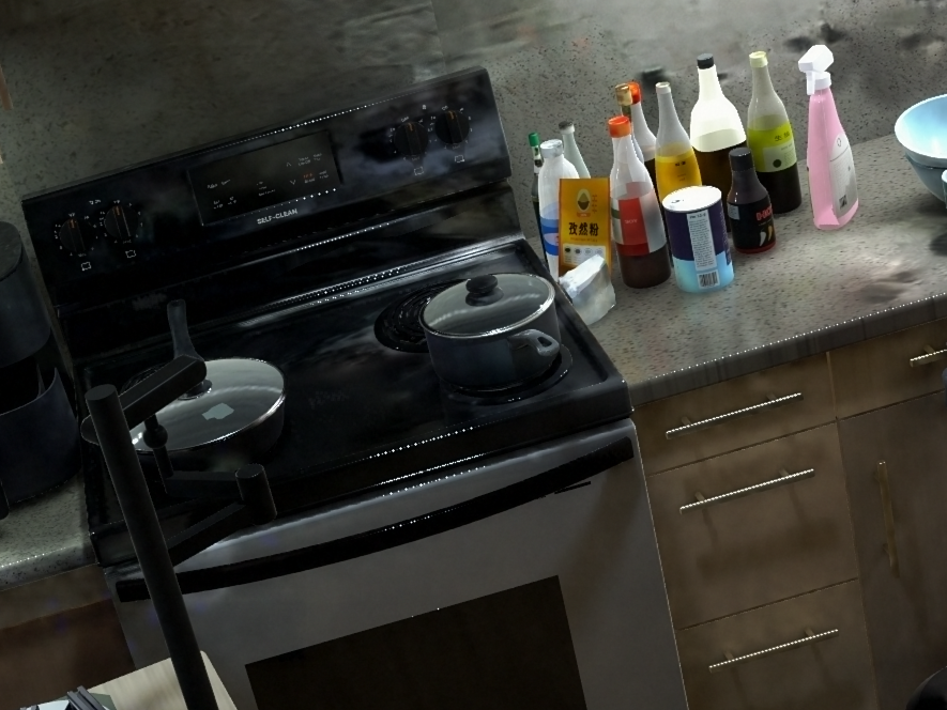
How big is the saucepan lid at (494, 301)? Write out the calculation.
Actual size ≈ 18.9 cm
Edge pixels: (420, 320), (551, 287)
Size in the image = √((551 - 420)² + (320 - 287)²) = 135 px
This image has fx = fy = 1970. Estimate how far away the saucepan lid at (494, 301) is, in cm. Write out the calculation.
Distance = focal length × actual size / size in the image = 1970 × 18.9 / 135 = 275.8 cm
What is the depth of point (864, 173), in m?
3.21
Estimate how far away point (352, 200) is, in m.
3.09
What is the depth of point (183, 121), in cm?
316.1
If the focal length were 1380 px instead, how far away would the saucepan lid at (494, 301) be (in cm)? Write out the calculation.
Distance = focal length × actual size / size in the image = 1380 × 18.9 / 135 = 193.2 cm
